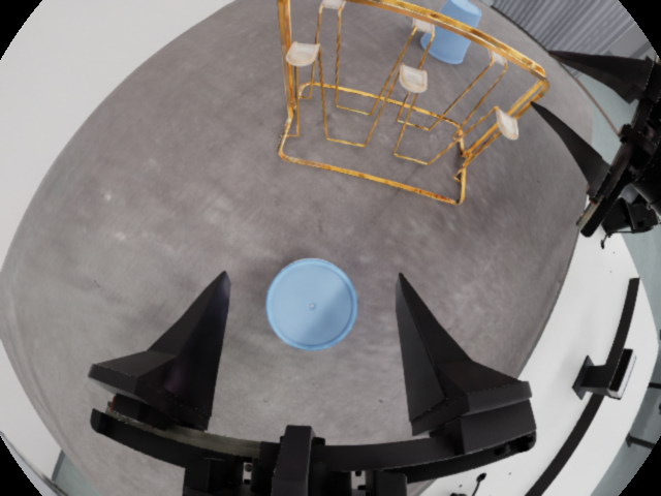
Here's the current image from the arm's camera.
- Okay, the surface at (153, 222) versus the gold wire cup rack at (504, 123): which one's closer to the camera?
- The gold wire cup rack at (504, 123)
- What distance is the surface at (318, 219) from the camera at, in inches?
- 11 inches
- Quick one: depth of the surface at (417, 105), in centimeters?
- 31 centimeters
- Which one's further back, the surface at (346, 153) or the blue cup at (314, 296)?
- The surface at (346, 153)
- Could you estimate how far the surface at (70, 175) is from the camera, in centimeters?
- 26 centimeters
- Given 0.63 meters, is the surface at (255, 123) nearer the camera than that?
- Yes
